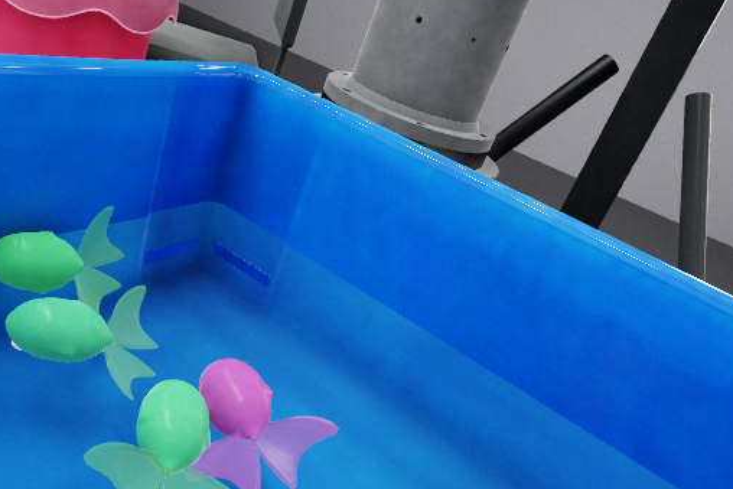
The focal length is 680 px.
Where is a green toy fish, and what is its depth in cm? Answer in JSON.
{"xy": [13, 263], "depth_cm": 19.1}
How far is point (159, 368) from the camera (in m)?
0.219
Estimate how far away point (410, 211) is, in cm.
22.6
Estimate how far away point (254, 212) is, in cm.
26.8
